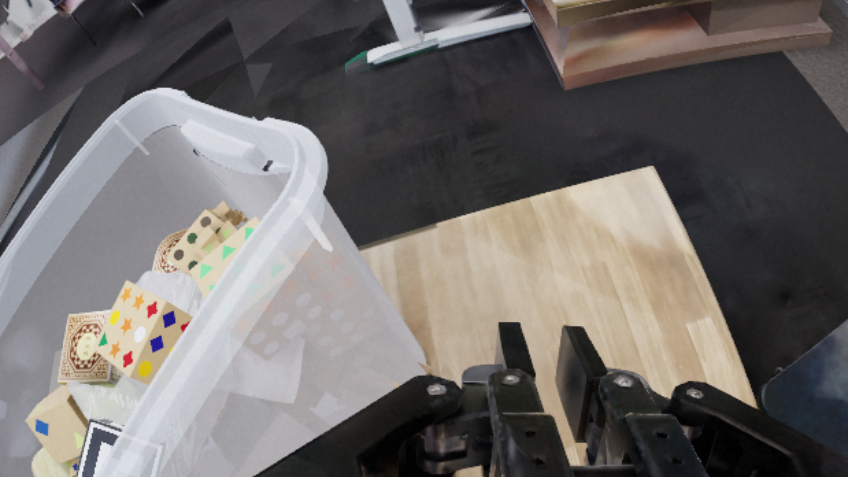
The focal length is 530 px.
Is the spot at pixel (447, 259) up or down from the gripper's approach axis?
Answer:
Down
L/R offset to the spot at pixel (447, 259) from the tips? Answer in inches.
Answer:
Left by 1.4 in
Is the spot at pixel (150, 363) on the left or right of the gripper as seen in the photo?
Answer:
Left
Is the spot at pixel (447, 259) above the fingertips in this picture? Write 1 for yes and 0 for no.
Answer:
1
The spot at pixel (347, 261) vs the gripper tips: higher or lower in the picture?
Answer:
Higher
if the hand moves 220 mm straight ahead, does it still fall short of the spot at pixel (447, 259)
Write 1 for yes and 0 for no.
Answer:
1
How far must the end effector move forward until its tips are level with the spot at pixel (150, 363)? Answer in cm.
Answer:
Roughly 11.7 cm
